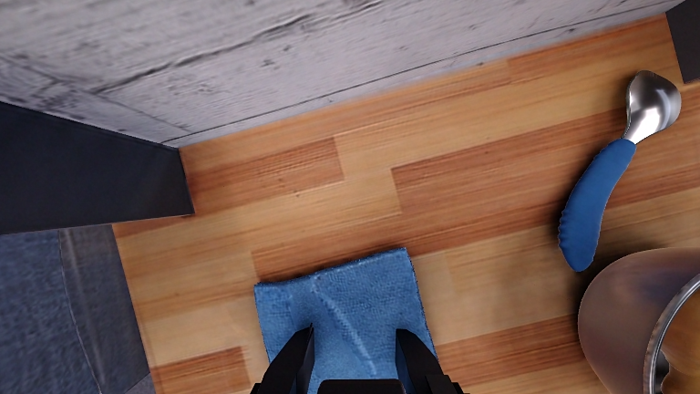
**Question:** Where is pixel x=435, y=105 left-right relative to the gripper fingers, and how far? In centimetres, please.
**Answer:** 5.3 centimetres to the right.

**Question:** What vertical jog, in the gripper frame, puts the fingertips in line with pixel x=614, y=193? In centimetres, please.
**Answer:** 9.3 centimetres up.

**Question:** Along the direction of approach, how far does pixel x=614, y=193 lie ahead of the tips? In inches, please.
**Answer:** About 0.3 inches.

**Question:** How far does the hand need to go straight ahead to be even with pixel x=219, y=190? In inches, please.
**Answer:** About 0.6 inches.

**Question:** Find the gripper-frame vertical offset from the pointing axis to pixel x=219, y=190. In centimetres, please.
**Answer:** 9.5 centimetres up.

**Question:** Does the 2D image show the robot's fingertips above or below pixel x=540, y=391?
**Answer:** Above.

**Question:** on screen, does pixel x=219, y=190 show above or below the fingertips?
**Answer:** Above.

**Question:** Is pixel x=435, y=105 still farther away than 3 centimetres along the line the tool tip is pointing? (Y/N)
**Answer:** N.

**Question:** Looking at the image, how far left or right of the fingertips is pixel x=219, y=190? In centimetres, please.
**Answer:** 9.2 centimetres to the left.

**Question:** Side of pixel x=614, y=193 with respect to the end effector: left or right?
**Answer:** Right.

